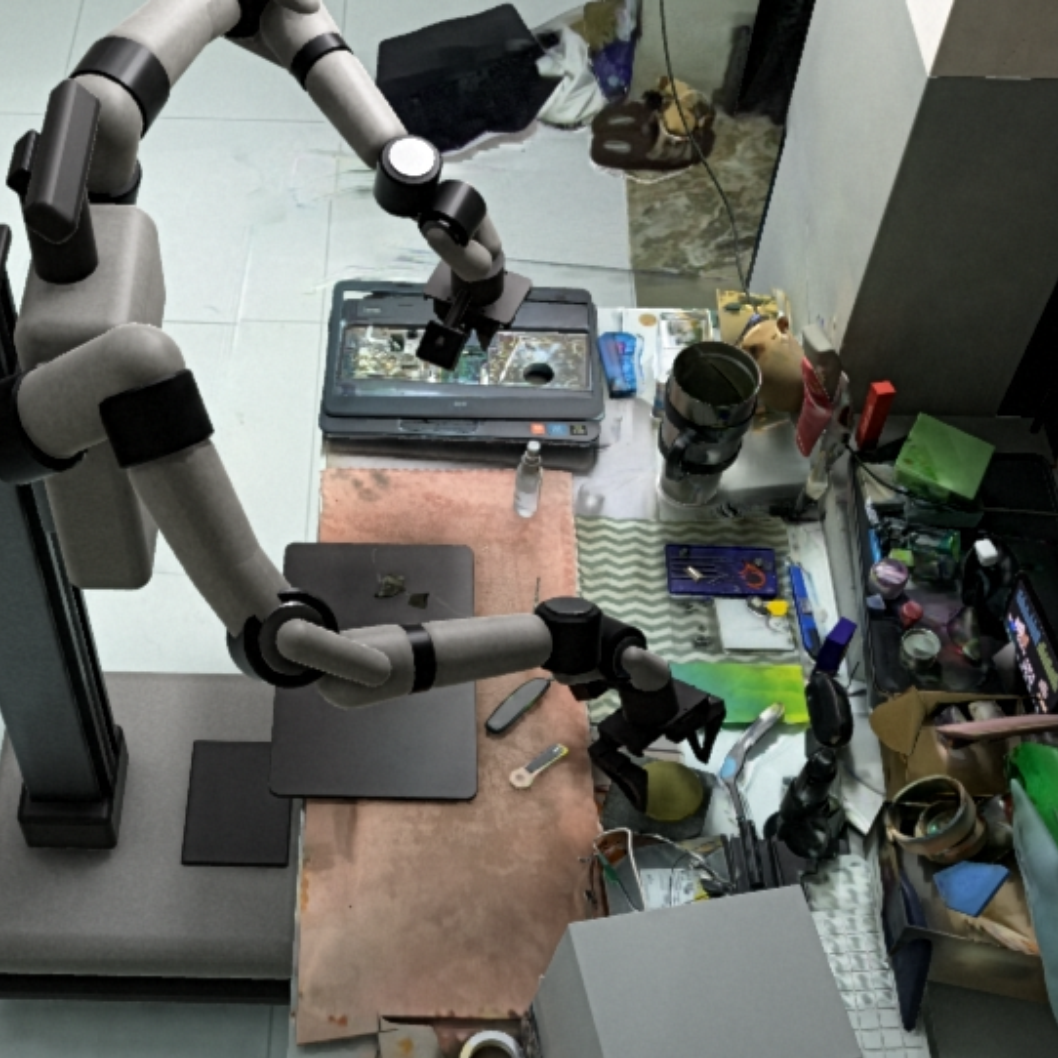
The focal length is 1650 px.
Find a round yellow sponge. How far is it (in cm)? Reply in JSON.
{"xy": [670, 793], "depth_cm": 171.5}
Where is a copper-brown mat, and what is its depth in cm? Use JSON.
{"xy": [516, 881], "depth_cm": 166.7}
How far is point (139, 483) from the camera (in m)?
1.398
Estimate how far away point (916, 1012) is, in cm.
149.9
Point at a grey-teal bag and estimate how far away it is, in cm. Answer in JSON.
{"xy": [1031, 855], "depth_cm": 145.3}
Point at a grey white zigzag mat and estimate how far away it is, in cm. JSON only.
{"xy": [625, 578], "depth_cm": 189.8}
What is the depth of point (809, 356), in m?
1.843
